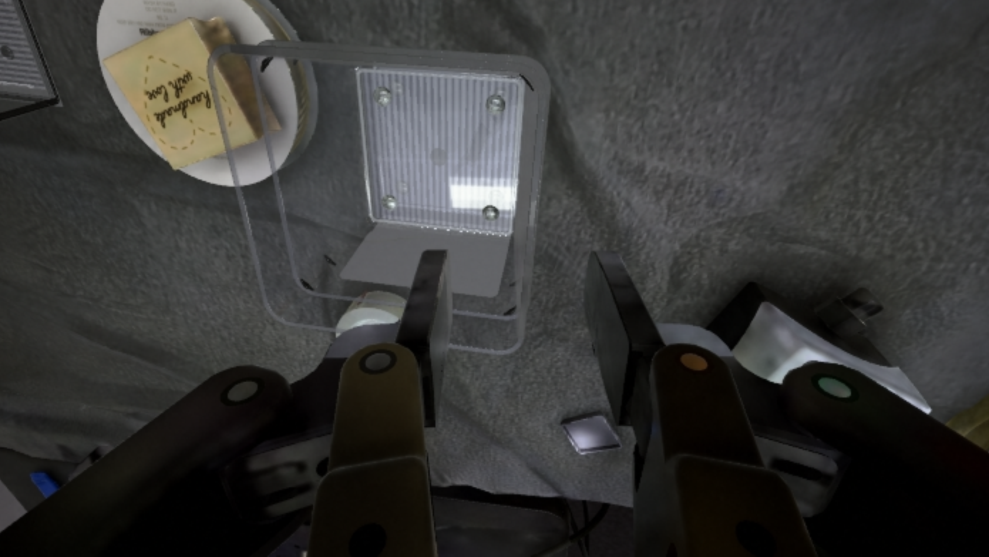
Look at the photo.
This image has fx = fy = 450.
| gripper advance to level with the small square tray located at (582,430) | 4.7 inches |
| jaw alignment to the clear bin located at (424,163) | Left 1.6 inches / up 0.1 inches |
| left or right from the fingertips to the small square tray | Right |
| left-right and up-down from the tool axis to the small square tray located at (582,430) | Right 2.2 inches / down 7.7 inches |
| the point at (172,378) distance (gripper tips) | 14.3 inches |
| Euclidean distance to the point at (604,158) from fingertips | 4.9 inches |
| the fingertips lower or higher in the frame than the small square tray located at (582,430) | Higher |
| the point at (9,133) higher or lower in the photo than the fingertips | Higher |
